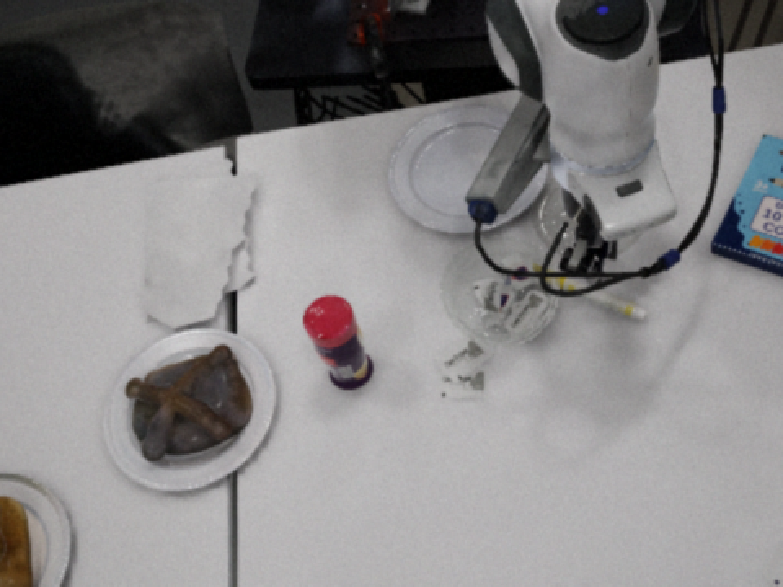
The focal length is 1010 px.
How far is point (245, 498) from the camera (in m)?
1.03
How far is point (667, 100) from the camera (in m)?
1.21
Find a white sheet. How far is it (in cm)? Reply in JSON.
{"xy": [176, 271], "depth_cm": 118.0}
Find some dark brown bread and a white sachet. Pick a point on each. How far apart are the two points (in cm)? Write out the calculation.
Dark brown bread: pixel (180, 423), depth ≈ 105.0 cm
White sachet: pixel (478, 387), depth ≈ 104.8 cm
Gap in the image plane ≈ 31.3 cm
Depth gap = 105.0 - 104.8 = 0.2 cm
Total distance = √(gap in the image plane² + depth gap²) = √(31.3² + 0.2²) = 31.3 cm
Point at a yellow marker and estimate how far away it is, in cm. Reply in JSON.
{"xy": [633, 312], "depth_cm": 105.2}
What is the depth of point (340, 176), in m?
1.22
